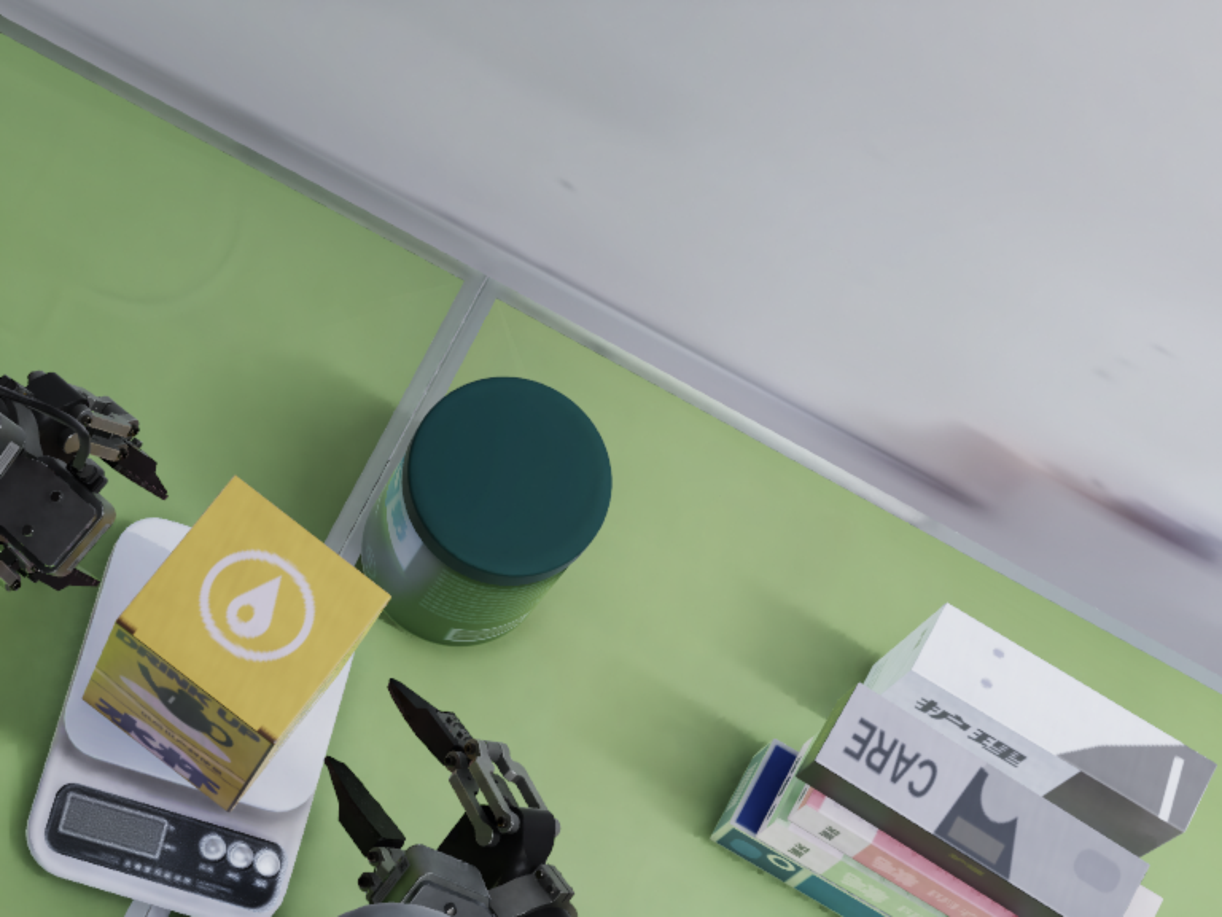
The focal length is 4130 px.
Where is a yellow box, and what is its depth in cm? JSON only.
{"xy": [183, 637], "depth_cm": 196.6}
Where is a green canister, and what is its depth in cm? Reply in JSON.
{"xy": [486, 487], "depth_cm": 206.4}
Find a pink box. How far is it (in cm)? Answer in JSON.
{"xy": [871, 839], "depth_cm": 209.1}
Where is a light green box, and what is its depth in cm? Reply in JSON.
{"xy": [801, 849], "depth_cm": 214.0}
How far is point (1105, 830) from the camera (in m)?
2.167
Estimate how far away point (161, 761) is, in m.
2.112
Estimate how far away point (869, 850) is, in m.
2.101
